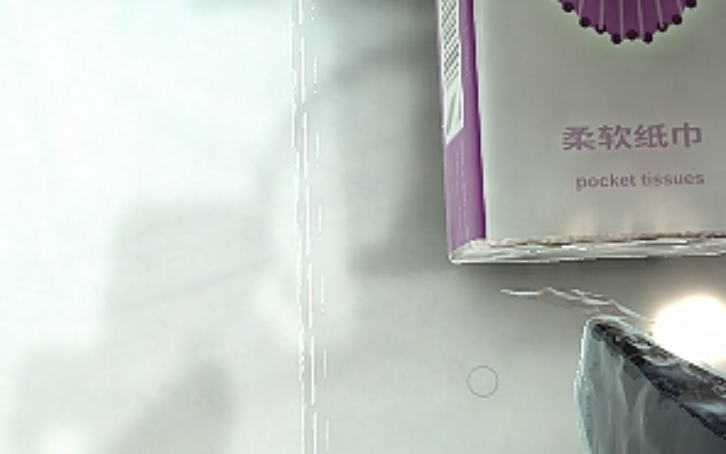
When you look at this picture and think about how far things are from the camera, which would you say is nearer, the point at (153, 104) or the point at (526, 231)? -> point at (526, 231)
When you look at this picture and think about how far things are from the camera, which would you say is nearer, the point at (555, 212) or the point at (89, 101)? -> point at (555, 212)
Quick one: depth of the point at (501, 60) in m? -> 0.159
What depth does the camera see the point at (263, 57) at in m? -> 0.194
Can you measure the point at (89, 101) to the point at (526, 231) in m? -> 0.094
